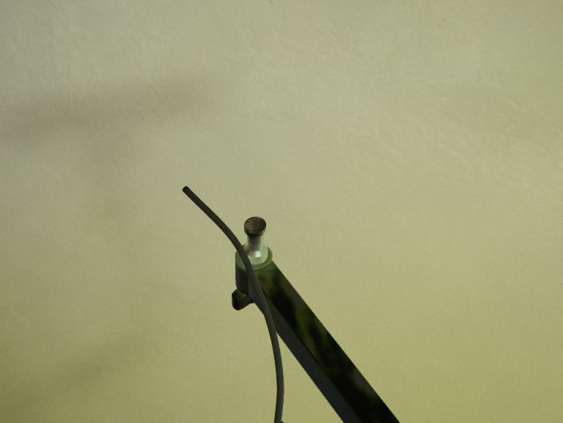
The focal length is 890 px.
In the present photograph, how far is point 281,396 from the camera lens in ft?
1.415

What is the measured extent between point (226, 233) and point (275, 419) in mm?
101

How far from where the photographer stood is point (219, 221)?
0.471m

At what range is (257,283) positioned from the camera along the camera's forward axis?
456mm

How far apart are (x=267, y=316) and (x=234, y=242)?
0.043 m

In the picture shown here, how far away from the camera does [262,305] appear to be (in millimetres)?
451

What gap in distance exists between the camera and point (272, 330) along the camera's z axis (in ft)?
1.460

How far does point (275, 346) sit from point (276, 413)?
0.033 m

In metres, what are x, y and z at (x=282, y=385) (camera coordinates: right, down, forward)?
(0.001, 0.085, 0.434)

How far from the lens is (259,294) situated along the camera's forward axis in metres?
0.453

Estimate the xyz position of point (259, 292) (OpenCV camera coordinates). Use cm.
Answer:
(-1.1, 4.1, 45.3)

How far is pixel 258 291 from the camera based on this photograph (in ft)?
1.488

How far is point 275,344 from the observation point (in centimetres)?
44.2

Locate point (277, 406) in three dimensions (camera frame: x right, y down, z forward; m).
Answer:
(-0.002, 0.094, 0.430)

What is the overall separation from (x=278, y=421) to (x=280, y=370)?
0.025m

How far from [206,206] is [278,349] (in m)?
0.088

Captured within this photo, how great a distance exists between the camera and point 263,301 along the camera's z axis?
1.481 feet

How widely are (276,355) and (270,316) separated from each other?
2.0 cm
